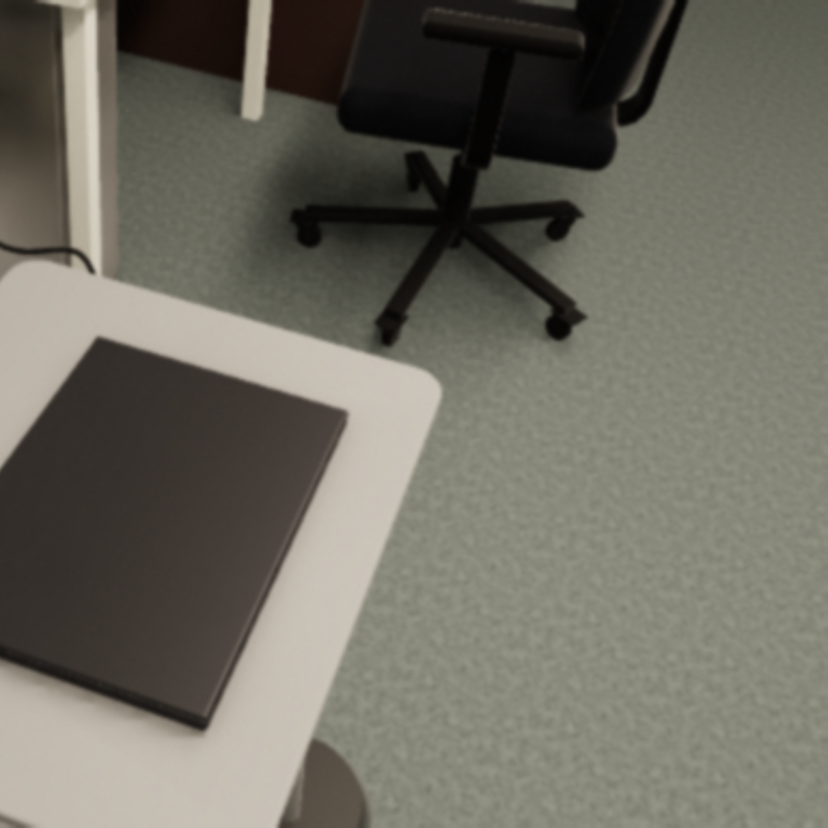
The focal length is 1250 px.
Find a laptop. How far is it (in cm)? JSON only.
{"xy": [111, 490], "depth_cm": 95.1}
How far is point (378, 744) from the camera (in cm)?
176.7
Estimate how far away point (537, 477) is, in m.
2.178
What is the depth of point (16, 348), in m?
1.088
